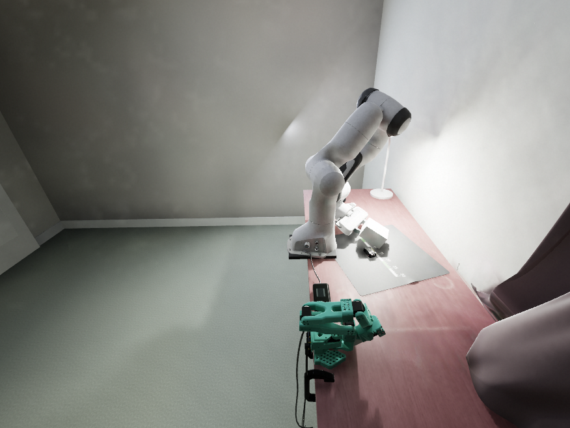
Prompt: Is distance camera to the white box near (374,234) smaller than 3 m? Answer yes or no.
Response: Yes

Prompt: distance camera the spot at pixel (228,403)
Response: It's roughly 1.32 m from the lens.

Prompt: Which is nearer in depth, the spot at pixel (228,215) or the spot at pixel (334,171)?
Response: Should be the spot at pixel (334,171).

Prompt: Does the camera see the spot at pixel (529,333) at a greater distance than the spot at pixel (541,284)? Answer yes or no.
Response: No

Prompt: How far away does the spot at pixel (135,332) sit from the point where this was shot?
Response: Close to 1.74 m.

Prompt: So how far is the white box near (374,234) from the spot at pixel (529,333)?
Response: Close to 0.63 m.

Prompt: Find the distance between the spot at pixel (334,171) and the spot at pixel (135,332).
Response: Estimated: 1.66 m.

